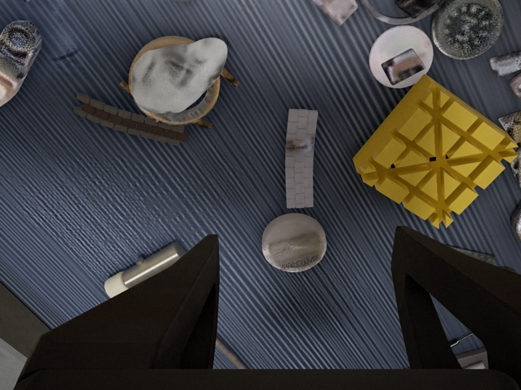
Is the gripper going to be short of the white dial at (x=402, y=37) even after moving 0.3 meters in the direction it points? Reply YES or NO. NO
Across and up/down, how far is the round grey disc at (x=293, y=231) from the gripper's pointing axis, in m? right: 0.004, then down: 0.062
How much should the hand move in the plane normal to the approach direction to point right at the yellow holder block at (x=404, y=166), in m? right: 0.052, then down: 0.024
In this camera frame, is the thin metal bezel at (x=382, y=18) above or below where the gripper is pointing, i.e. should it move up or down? up
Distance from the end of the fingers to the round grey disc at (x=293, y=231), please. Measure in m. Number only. 0.120
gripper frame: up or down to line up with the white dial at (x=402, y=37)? up
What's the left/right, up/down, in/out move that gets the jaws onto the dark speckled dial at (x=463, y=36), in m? right: 0.070, then up: 0.032, then forward: 0.105
